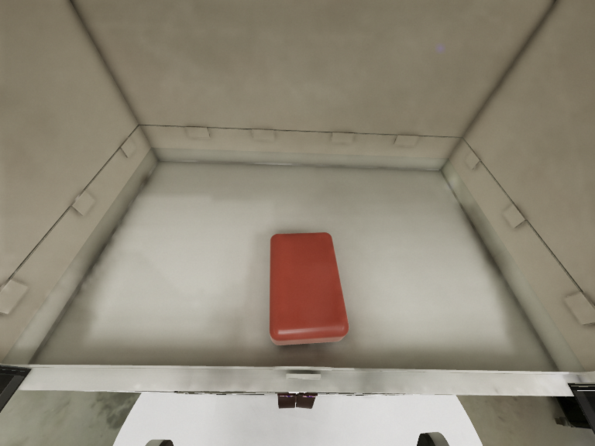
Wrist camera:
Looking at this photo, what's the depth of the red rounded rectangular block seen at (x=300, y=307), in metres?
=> Roughly 0.183 m.
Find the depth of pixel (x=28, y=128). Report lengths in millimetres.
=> Roughly 177 mm.
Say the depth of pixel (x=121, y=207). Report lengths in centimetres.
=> Roughly 27.6 cm.
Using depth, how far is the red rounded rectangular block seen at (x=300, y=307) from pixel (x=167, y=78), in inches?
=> Roughly 11.4 in.
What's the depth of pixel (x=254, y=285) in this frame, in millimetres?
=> Roughly 231 mm.
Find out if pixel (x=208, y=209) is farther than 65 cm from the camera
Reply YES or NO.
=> NO.
